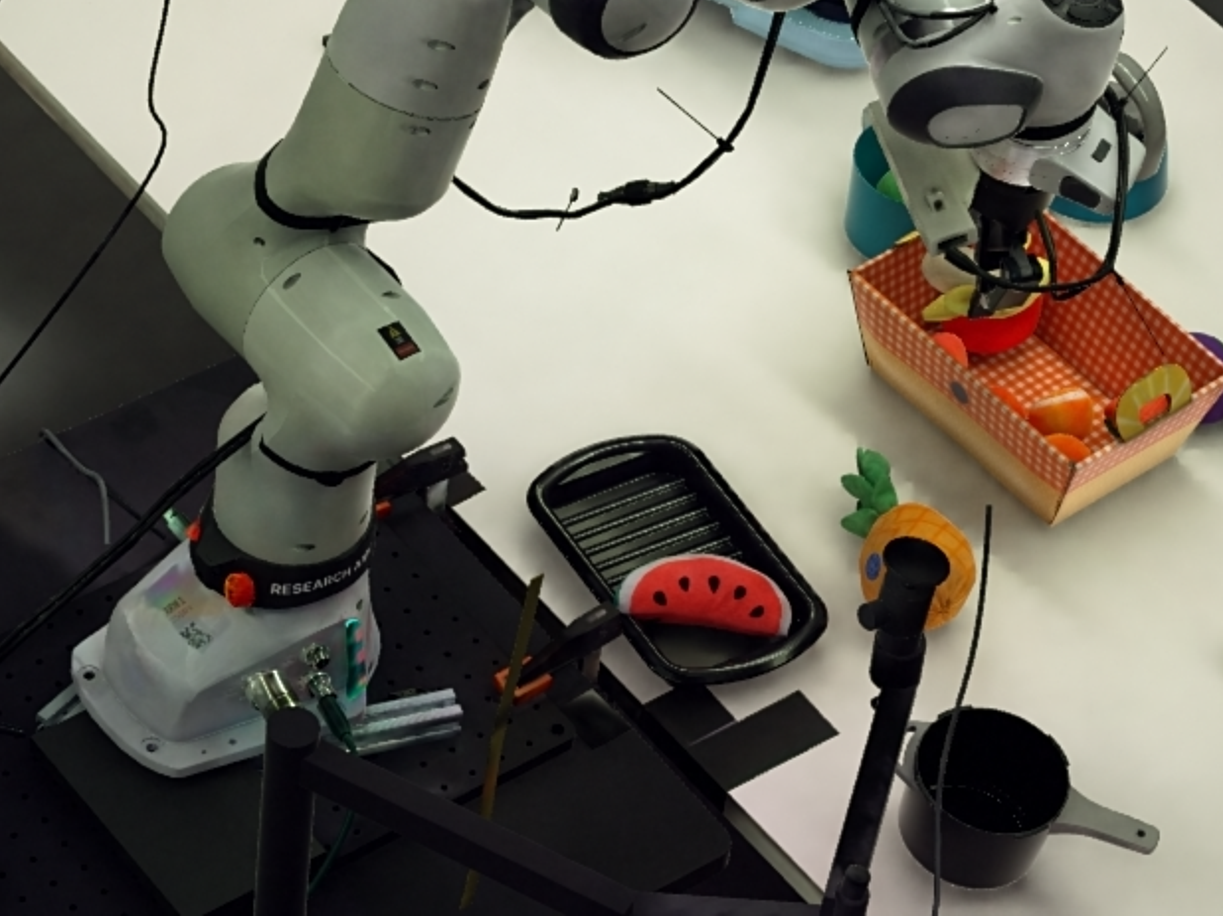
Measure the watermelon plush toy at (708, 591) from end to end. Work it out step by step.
Real size ≈ 12.5 cm
Edge pixels: (623, 580), (789, 602)
Size in the image = √((789 − 623)² + (602 − 580)²) = 167 px
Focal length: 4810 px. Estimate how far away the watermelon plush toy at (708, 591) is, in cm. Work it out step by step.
Distance from the camera = focal length × real size / size in the image = 4810 × 12.5 / 167 = 360.0 cm
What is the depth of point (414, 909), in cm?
337.0
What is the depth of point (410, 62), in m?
3.084
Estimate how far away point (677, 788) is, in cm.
347.4
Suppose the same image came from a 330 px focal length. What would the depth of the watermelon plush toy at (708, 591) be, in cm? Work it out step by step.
Distance from the camera = focal length × real size / size in the image = 330 × 12.5 / 167 = 24.7 cm
